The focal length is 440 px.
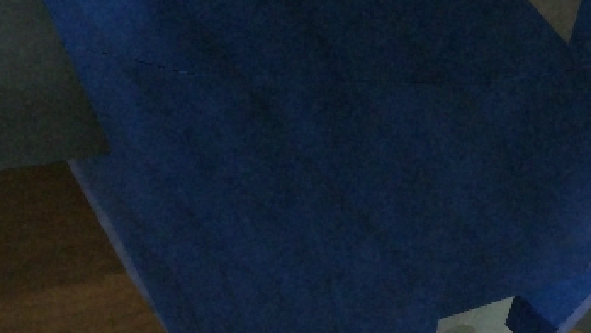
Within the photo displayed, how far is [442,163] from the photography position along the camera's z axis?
0.071 ft

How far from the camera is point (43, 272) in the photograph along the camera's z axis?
0.11m

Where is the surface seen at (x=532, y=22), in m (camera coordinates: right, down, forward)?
(0.010, -0.006, 0.018)

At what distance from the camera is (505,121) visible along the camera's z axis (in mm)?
20

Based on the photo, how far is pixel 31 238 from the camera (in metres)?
0.10

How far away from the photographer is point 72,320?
116 mm

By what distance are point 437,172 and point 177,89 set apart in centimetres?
1.3

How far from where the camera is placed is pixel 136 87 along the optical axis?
0.082 ft

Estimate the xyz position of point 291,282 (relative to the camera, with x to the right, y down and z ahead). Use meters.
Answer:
(0.000, 0.008, 0.029)

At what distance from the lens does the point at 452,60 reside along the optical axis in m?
0.02

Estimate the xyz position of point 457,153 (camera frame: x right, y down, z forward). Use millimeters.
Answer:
(8, -1, 21)

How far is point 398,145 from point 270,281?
13 mm

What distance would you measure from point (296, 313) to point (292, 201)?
0.01 m

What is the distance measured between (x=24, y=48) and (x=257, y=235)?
15 millimetres

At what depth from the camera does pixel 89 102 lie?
0.03m

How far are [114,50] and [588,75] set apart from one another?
0.02 m

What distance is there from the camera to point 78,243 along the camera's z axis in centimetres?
10.4

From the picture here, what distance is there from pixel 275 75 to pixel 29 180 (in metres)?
0.09
